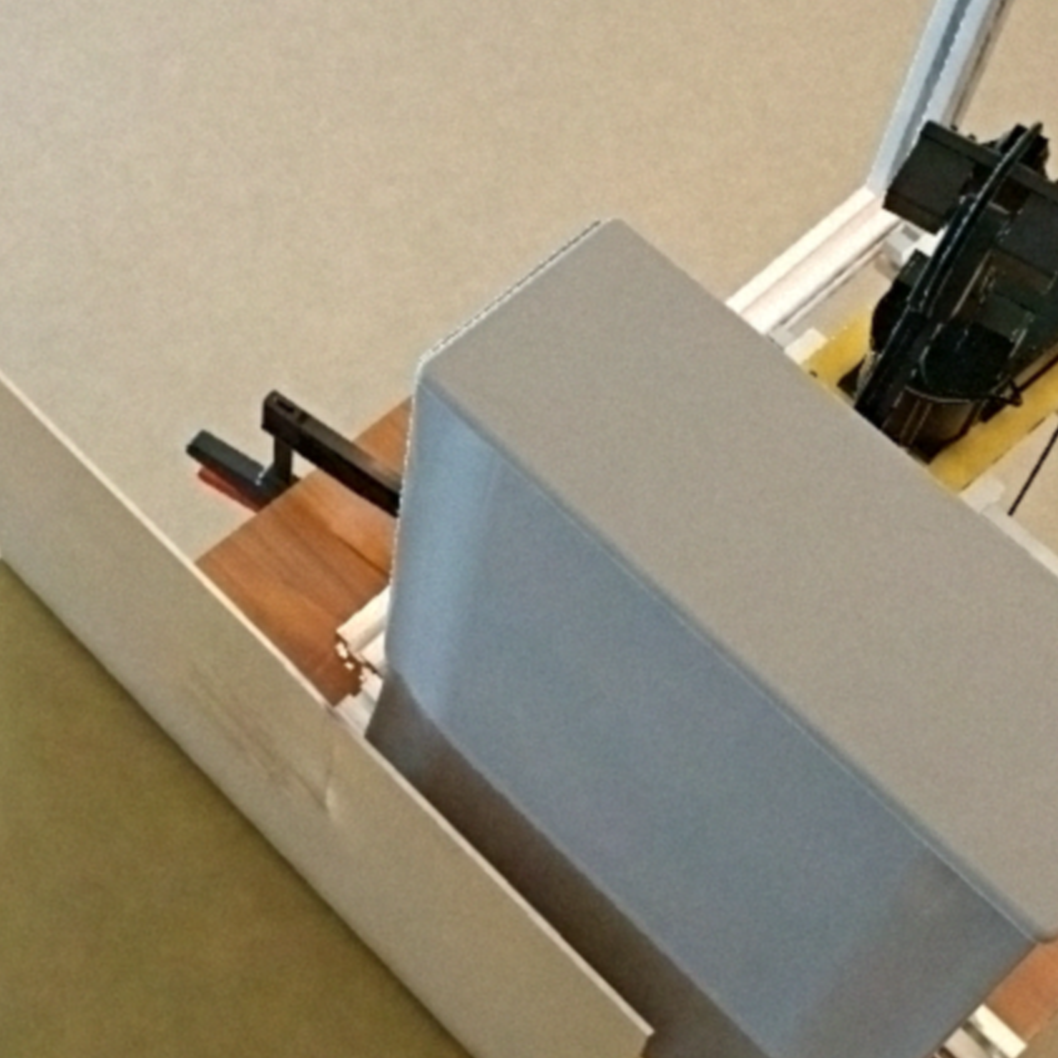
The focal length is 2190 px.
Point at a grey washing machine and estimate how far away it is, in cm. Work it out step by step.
Location: (760, 601)
Endpoints: (414, 395), (1017, 968)
Apparent span = √((1017 − 414)² + (968 − 395)²) = 832 px
Real span ≈ 38.3 cm
Distance from the camera = focal length × real span / apparent span = 2190 × 38.3 / 832 = 100.8 cm
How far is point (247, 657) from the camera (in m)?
1.367
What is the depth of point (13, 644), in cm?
166.5
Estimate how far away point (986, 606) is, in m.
0.985
